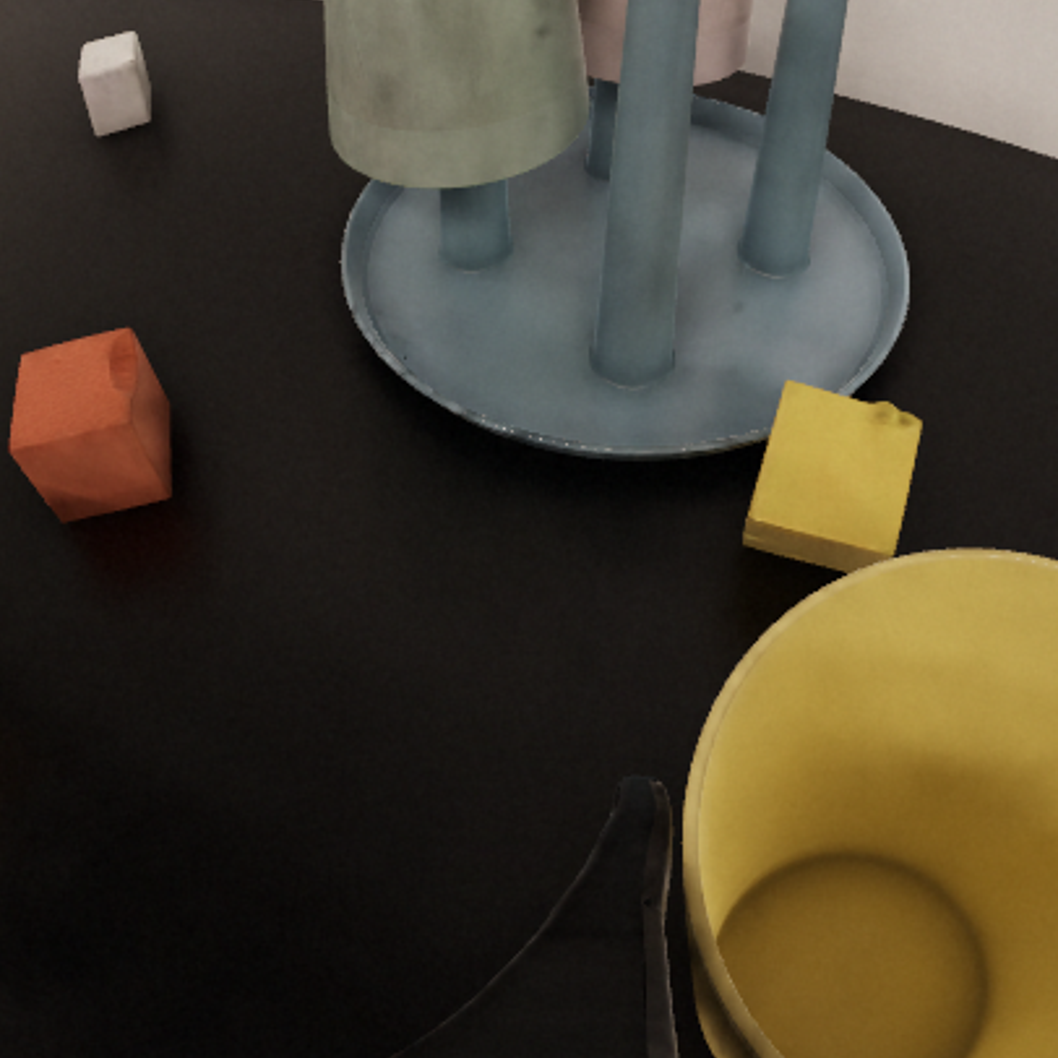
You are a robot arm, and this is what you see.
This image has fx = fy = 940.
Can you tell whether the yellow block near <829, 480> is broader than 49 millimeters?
No.
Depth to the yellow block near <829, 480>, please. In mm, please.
206 millimeters.
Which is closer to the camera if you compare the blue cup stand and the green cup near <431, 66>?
The green cup.
